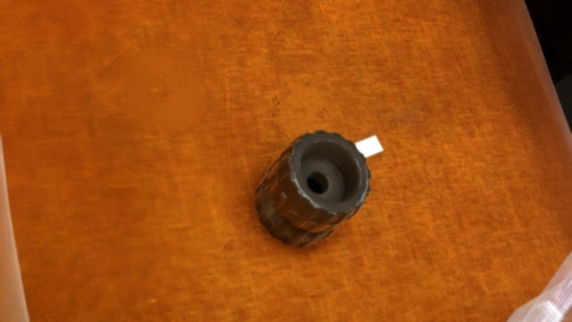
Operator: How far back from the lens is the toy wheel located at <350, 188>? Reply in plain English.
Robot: Measured from the camera, the toy wheel located at <350, 188> is 0.568 meters away.
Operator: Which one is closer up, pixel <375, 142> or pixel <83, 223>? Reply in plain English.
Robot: Of pixel <83, 223> and pixel <375, 142>, the one nearer the lens is pixel <83, 223>.
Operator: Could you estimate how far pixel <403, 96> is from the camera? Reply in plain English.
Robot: Pixel <403, 96> sits 0.685 meters from the camera.
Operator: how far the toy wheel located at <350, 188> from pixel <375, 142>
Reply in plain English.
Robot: The 3D distance between the toy wheel located at <350, 188> and pixel <375, 142> comes to 0.093 meters.
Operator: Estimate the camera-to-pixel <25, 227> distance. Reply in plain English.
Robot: In camera coordinates, pixel <25, 227> has a depth of 0.538 meters.
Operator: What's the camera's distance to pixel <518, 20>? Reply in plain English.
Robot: The distance between the lens and pixel <518, 20> is 0.804 meters.
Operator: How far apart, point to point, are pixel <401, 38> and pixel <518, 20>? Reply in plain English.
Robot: The direct distance between pixel <401, 38> and pixel <518, 20> works out to 0.156 meters.
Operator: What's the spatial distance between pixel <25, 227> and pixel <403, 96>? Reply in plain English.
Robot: Pixel <25, 227> and pixel <403, 96> sit about 0.302 meters from each other.
